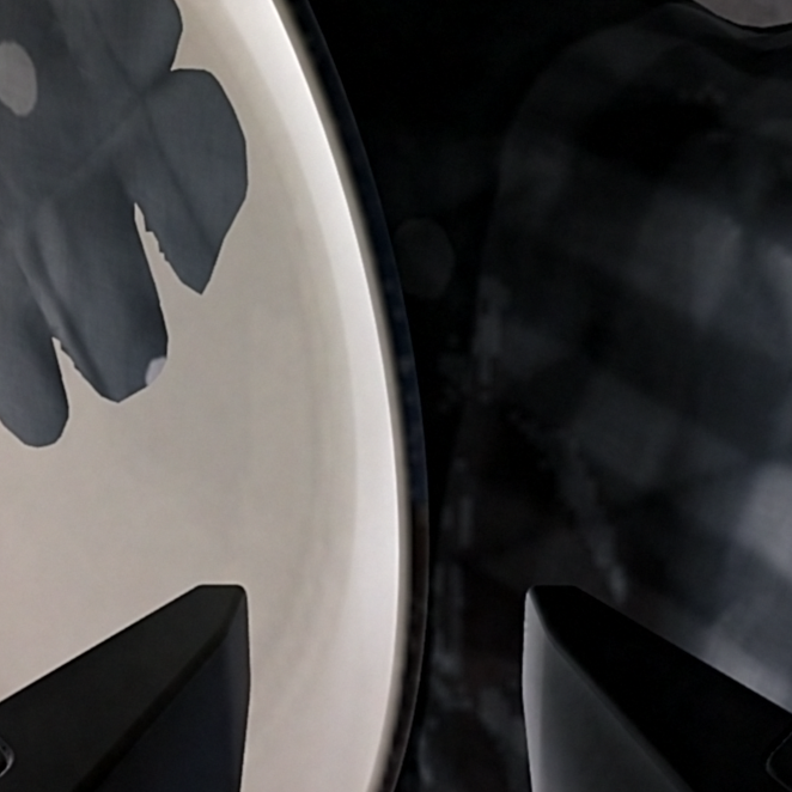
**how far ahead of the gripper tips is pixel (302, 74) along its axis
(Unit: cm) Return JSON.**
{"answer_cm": 2.8}

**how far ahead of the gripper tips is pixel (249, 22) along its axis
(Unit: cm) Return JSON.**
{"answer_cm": 4.9}

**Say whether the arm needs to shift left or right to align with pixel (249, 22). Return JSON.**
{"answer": "left"}

